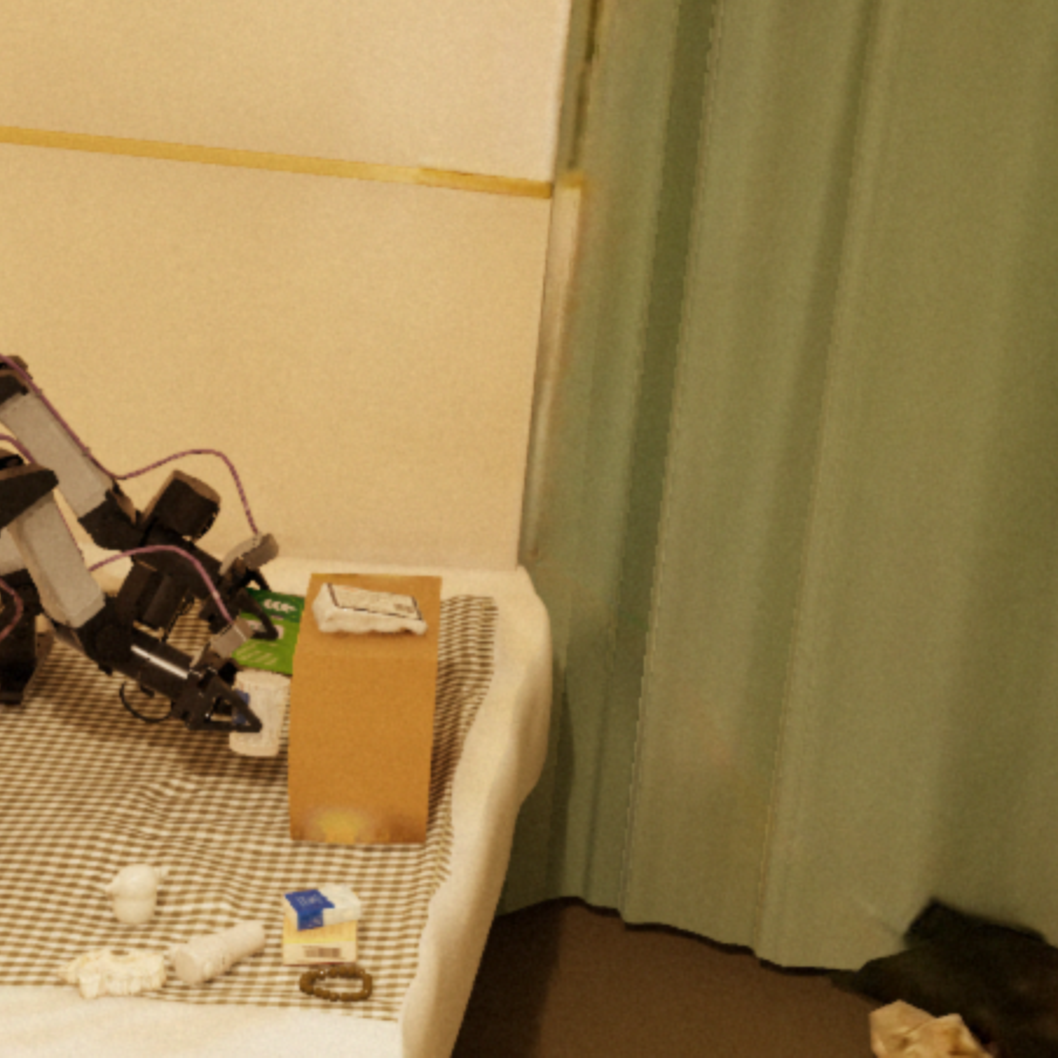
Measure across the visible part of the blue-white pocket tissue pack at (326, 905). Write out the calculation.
True span: about 7.8 cm
Opposite edges: (285, 913), (360, 900)
Apparent span = sqrt((360 - 285)^2 + (913 - 900)^2) = 76 px
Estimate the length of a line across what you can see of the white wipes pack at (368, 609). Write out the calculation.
True span: about 12.2 cm
Opposite edges: (311, 608), (418, 610)
Apparent span = sqrt((418 - 311)^2 + (610 - 608)^2) = 107 px
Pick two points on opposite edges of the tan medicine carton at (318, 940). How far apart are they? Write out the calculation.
True span: about 7.8 cm
Opposite edges: (281, 940), (357, 940)
Apparent span = 357 - 281 = 76 px
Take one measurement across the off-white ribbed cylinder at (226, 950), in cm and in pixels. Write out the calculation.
True span: about 10.1 cm
Opposite edges: (175, 967), (264, 938)
Apparent span = sqrt((264 - 175)^2 + (967 - 938)^2) = 94 px
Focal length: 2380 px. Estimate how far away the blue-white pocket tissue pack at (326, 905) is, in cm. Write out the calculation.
Distance = focal length * true span / apparent span = 2380 * 7.8 / 76 = 244.3 cm
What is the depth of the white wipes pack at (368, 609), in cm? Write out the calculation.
Distance = focal length * true span / apparent span = 2380 * 12.2 / 107 = 271.4 cm
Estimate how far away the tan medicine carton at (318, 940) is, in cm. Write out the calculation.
Distance = focal length * true span / apparent span = 2380 * 7.8 / 76 = 244.3 cm
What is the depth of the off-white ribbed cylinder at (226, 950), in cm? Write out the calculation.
Distance = focal length * true span / apparent span = 2380 * 10.1 / 94 = 255.7 cm
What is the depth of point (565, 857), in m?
3.782
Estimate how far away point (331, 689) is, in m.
2.644
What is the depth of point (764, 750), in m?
3.586
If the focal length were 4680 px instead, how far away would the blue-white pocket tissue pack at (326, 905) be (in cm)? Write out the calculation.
Distance = focal length * true span / apparent span = 4680 * 7.8 / 76 = 480.3 cm
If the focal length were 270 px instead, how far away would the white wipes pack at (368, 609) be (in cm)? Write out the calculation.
Distance = focal length * true span / apparent span = 270 * 12.2 / 107 = 30.8 cm
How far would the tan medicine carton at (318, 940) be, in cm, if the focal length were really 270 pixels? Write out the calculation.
Distance = focal length * true span / apparent span = 270 * 7.8 / 76 = 27.7 cm
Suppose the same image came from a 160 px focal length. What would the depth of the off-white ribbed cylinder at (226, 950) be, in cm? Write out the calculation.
Distance = focal length * true span / apparent span = 160 * 10.1 / 94 = 17.2 cm
